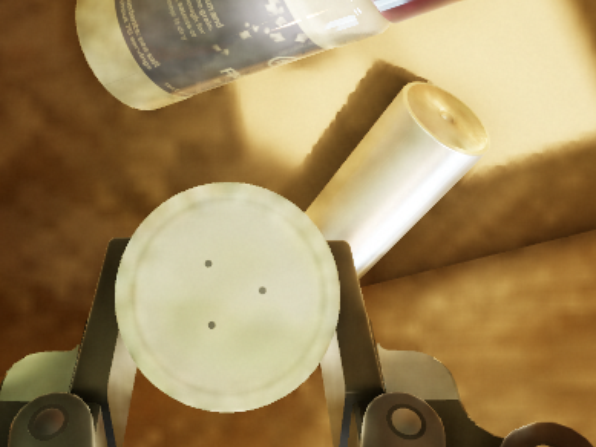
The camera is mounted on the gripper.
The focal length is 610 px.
Between the shiny silver cylinder near (382, 172) and the white spice shaker near (270, 294), the greater distance from the camera belongs to the shiny silver cylinder.
distance from the white spice shaker near (270, 294) to the shiny silver cylinder near (382, 172) is roughly 0.089 metres
Point (149, 123) sits 0.232 metres from the camera.
The z-distance from the camera to point (497, 340) is 0.202 metres.
The 3D distance between point (68, 253) and point (149, 123) comes to 0.103 metres.
Along the camera's viewing axis, point (412, 159) is 0.179 metres out.
